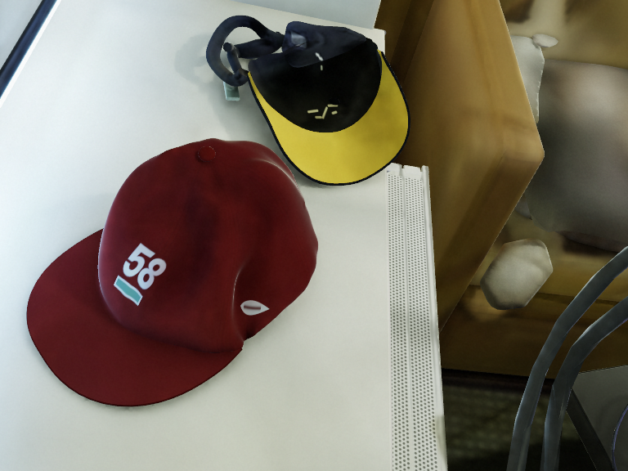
From this vantage point, how far off is point (x=238, y=460)? 0.578 metres
How far from the maroon cap at pixel (x=168, y=264) is point (x=80, y=142)? 0.252 metres
whether the maroon cap at pixel (x=168, y=264) is farther from the viewer than point (x=415, y=332)
Yes or no? no
Point (x=80, y=142) vs point (x=112, y=275), which is nearer the lens? point (x=112, y=275)
What's the z-distance of point (x=360, y=230) from the camera? 0.769 metres
